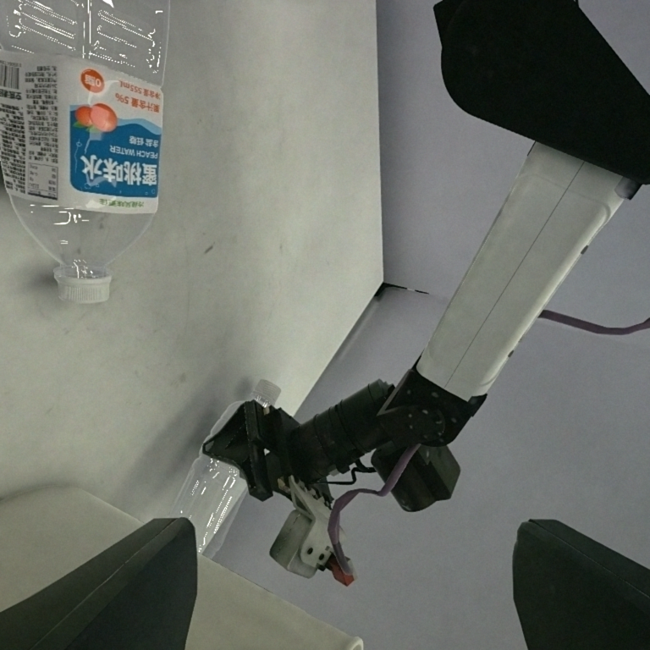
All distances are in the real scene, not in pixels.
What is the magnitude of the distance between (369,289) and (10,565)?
0.672m

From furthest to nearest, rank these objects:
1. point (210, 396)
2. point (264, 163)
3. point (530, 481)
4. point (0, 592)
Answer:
1. point (530, 481)
2. point (210, 396)
3. point (264, 163)
4. point (0, 592)

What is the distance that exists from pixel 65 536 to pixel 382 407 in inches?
9.70

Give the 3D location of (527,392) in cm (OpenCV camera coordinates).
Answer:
(32.8, 10.9, 70.3)

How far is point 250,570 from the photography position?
22.55 inches

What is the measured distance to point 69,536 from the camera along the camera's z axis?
0.275 metres

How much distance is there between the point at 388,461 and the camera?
16.25 inches

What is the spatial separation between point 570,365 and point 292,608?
2.097 ft

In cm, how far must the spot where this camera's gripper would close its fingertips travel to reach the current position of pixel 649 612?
4.0

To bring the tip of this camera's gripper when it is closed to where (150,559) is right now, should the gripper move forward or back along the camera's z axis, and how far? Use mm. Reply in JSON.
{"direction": "back", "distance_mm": 17}

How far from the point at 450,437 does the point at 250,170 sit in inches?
12.25

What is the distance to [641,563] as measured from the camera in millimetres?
518

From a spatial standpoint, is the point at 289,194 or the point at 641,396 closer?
the point at 289,194

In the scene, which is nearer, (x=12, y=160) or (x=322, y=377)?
(x=12, y=160)

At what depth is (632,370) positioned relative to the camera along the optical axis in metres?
0.703

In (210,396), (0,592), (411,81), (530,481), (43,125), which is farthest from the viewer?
(411,81)

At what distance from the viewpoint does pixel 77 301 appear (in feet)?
0.859

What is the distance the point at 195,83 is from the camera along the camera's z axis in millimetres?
343

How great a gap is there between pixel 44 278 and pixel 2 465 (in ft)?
0.426

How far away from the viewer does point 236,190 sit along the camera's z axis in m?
0.422

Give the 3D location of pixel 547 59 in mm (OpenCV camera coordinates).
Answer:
(106, -126, 207)

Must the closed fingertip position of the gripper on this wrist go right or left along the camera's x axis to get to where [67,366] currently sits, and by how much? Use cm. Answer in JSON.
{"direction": "left", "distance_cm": 19.2}

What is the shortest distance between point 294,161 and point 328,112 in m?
0.088

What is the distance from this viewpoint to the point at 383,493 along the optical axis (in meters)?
0.397

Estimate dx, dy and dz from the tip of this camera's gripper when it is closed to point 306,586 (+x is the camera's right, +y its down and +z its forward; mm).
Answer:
(-28, 287, 484)

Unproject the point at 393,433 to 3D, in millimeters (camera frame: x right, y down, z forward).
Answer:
(59, 92, 369)

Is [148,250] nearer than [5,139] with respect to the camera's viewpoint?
No
